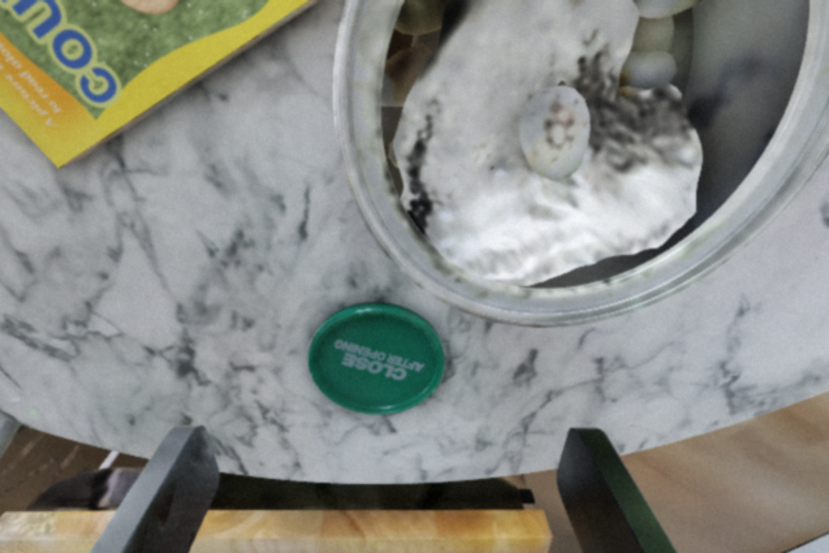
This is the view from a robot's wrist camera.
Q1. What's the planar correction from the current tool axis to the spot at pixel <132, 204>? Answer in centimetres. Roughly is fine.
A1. In the tool frame, pointing the fingers straight at the spot at pixel <132, 204> calls for a shift of 14 centimetres to the left and 2 centimetres up.

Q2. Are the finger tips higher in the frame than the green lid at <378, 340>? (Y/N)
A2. N.

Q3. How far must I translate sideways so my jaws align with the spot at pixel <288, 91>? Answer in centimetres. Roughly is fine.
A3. 5 centimetres to the left, more or less.

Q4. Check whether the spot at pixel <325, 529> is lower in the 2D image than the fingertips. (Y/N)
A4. Y.

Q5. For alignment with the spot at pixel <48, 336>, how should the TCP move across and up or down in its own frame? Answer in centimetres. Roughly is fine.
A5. It's 22 centimetres to the left and 6 centimetres down in the gripper's frame.

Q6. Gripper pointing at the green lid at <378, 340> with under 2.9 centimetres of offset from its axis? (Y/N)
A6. N

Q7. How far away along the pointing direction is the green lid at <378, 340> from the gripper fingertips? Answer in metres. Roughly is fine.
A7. 0.12 metres along the approach axis.

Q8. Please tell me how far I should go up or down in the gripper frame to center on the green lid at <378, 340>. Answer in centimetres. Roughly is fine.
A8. It's 6 centimetres down.

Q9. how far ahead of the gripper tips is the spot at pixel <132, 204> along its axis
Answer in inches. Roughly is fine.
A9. Still 5 inches.

